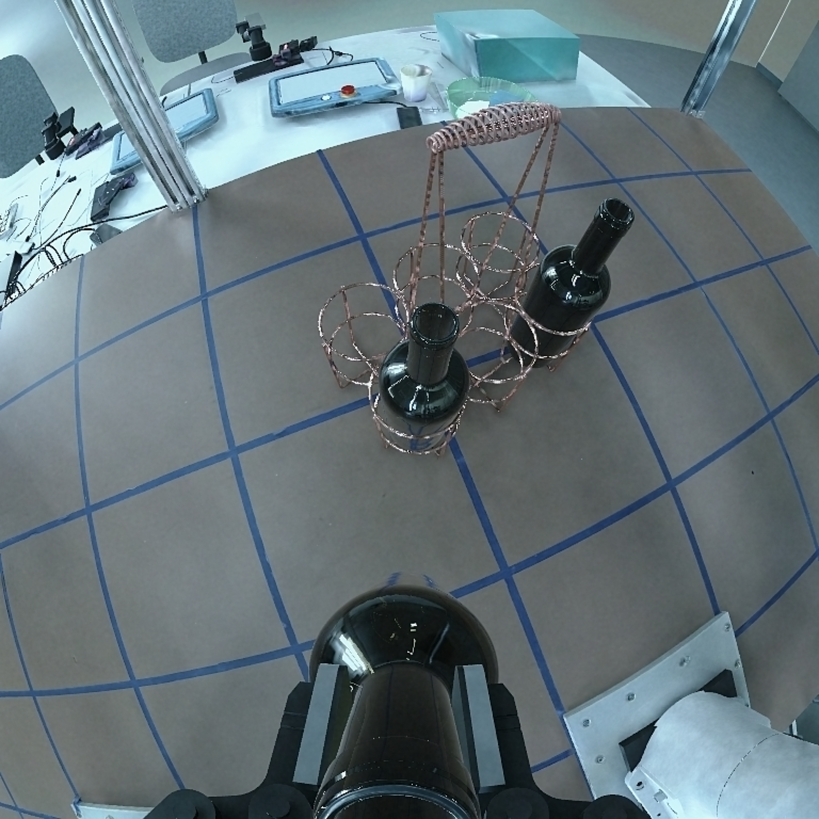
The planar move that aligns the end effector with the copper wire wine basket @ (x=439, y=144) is 18mm to the right and 180mm up.
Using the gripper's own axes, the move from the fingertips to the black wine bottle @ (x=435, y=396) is 21mm to the right, 24mm up and 224mm forward.
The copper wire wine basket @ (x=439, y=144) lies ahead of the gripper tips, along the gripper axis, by 159mm.
